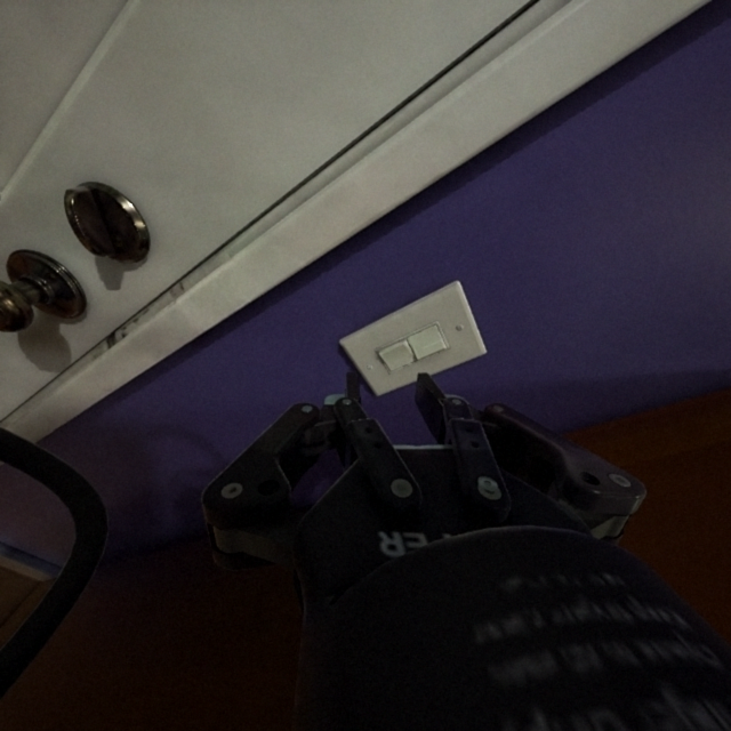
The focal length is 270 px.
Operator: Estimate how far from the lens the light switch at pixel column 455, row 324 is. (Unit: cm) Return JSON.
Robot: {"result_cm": 24.7}
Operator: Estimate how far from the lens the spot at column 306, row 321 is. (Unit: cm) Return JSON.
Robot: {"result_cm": 26.8}
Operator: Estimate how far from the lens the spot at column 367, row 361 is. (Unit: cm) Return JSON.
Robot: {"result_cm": 27.8}
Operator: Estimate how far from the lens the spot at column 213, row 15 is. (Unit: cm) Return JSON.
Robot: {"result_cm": 16.1}
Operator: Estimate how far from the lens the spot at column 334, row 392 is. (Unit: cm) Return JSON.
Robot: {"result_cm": 31.5}
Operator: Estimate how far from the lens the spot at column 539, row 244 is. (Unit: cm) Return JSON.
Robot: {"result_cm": 21.6}
